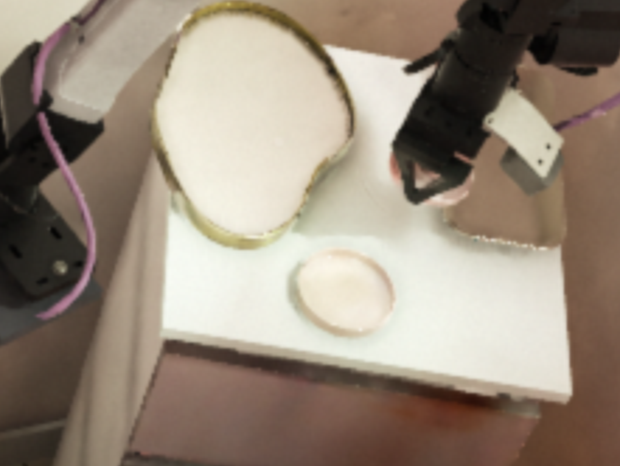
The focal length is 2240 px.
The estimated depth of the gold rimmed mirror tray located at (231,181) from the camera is 197 cm.
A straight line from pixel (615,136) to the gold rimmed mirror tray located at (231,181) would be 56 cm long.
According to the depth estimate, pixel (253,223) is 194 cm from the camera.
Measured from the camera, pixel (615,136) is 236 cm away.
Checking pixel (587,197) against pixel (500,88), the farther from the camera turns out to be pixel (587,197).
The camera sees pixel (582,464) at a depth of 253 cm.
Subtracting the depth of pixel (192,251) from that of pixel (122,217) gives 50 cm.
